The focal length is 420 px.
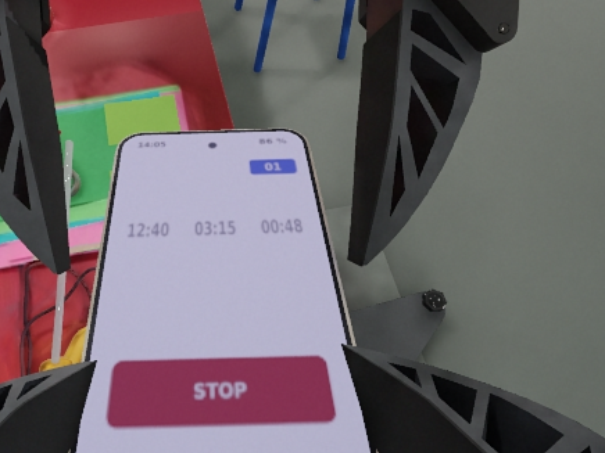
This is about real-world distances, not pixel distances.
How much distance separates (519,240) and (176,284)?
1.594 meters

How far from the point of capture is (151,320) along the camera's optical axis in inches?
4.62

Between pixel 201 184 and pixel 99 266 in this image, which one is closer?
pixel 99 266

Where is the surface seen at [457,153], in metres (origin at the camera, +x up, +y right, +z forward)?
(0.256, 0.517, 1.655)

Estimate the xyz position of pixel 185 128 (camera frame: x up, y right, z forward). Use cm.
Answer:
(14.8, -17.9, 61.1)

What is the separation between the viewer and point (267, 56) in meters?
1.687

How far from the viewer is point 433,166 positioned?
0.411 feet

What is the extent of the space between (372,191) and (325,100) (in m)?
1.590

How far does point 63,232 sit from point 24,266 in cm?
46.8

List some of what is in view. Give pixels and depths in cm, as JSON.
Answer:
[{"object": "long white stick", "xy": [54, 356], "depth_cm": 36.4}, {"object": "blue stool", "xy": [271, 13], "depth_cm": 144.4}]

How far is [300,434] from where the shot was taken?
10.7 cm

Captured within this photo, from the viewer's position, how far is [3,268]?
0.473 meters

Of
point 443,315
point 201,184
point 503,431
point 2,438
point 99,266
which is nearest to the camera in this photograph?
point 2,438

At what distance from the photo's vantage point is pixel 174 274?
12.8cm

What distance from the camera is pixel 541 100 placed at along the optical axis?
183.0cm

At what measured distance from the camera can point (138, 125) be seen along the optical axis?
59.4 centimetres

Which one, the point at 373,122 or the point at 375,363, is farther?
the point at 373,122

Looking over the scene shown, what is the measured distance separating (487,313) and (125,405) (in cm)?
145.7
